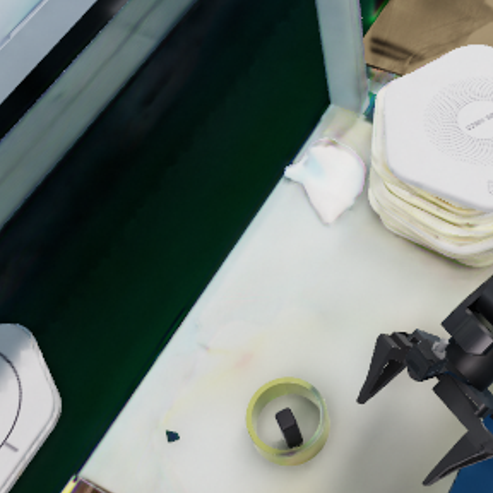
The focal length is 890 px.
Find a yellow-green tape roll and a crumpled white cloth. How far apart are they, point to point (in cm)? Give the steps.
Yellow-green tape roll: pixel (252, 416), depth ≈ 98.0 cm
Crumpled white cloth: pixel (319, 173), depth ≈ 117.8 cm
Offset in the image plane ≈ 28.1 cm
Depth offset = 117.8 − 98.0 = 19.8 cm
Distance = √(offset in the image plane² + depth offset²) = √(28.1² + 19.8²) = 34.4 cm
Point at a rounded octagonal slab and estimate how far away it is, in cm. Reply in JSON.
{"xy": [445, 245], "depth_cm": 105.4}
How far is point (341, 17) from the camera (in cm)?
112.1
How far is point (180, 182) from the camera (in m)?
1.259
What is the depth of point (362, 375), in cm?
101.6
